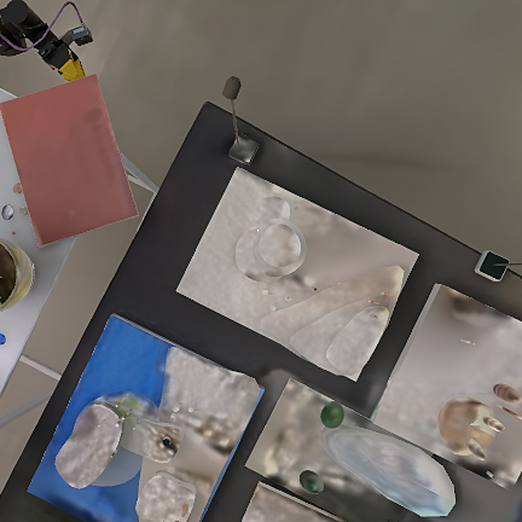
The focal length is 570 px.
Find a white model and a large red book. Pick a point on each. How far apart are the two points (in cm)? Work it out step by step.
White model: pixel (315, 295), depth ≈ 133.2 cm
Large red book: pixel (73, 117), depth ≈ 140.6 cm
Gap across the image ≈ 73.3 cm
Depth gap = 140.6 − 133.2 = 7.4 cm
Distance = √(gap across the image² + depth gap²) = √(73.3² + 7.4²) = 73.7 cm
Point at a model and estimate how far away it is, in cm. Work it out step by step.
Pixel: (452, 394)
Edges: (448, 460), (516, 319)
Span in the image = √((516 − 448)² + (460 − 319)²) = 157 px
True span ≈ 36.9 cm
Depth = focal length × true span ÷ span in the image = 570 × 36.9 ÷ 157 = 134.0 cm
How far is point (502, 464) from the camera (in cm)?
132.7
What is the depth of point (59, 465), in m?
1.323
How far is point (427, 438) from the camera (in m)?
1.339
